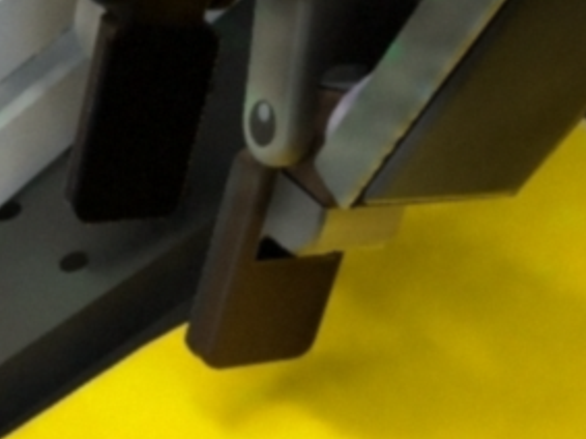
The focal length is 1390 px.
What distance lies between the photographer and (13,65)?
0.899ft

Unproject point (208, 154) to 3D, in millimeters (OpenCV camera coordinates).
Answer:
(-17, -13, 282)

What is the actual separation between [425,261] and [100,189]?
6.0 centimetres

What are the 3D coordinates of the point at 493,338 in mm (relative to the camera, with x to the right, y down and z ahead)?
(34, 20, 233)

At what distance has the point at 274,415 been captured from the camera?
22.9 cm

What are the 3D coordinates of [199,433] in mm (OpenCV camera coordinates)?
(-15, 36, 229)

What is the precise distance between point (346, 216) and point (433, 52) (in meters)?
0.038

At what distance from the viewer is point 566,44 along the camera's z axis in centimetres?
16.8

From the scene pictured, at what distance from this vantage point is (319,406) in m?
0.228

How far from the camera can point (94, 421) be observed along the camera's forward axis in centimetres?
23.6

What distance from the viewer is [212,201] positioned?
269 mm

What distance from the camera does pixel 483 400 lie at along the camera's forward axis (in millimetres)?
222

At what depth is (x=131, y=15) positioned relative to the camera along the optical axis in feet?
0.769

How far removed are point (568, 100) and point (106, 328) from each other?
11.1 cm

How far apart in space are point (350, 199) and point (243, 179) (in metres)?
0.029

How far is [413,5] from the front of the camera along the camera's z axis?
19.8 cm
